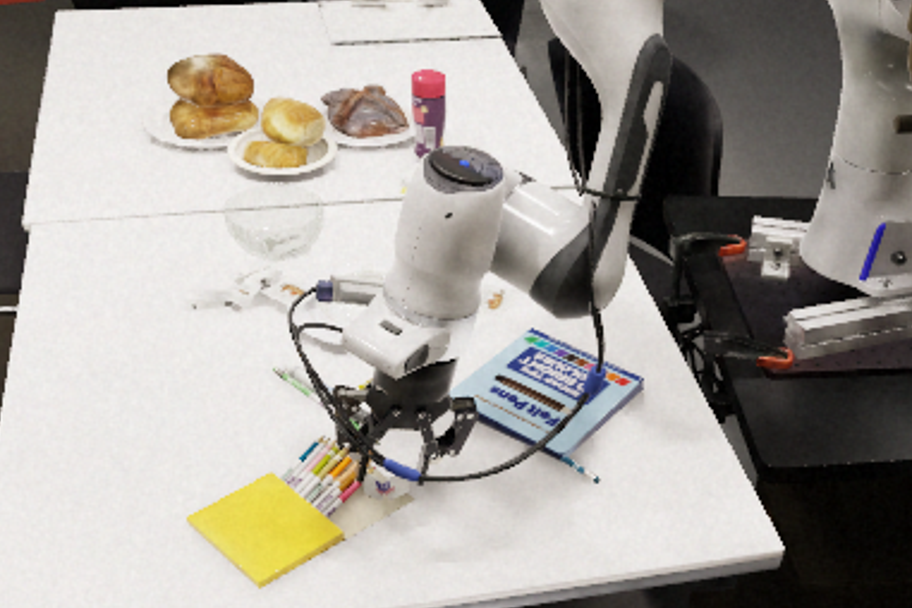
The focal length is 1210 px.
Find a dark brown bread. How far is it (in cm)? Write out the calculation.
Location: (379, 108)
Endpoints: (328, 118), (399, 106)
Size in the image = sqrt((399 - 328)^2 + (118 - 106)^2) = 72 px
Actual size: about 11.2 cm
Distance from the camera = focal length * actual size / size in the image = 1210 * 11.2 / 72 = 188.2 cm
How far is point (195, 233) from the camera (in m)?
1.577
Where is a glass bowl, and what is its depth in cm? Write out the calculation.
Location: (254, 216)
Endpoints: (225, 222), (325, 222)
Size in the image = 325 - 225 = 100 px
Actual size: about 12.1 cm
Distance from the camera = focal length * actual size / size in the image = 1210 * 12.1 / 100 = 146.4 cm
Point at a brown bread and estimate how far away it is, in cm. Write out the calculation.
Location: (247, 113)
Endpoints: (170, 119), (256, 122)
Size in the image = sqrt((256 - 170)^2 + (122 - 119)^2) = 86 px
Actual size: about 12.2 cm
Distance from the camera = focal length * actual size / size in the image = 1210 * 12.2 / 86 = 171.7 cm
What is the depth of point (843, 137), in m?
1.377
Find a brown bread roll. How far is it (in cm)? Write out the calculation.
Location: (197, 80)
Endpoints: (168, 80), (253, 80)
Size in the image = 253 - 168 = 85 px
Actual size: about 12.0 cm
Distance from the camera = focal length * actual size / size in the image = 1210 * 12.0 / 85 = 170.8 cm
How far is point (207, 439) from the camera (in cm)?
127.1
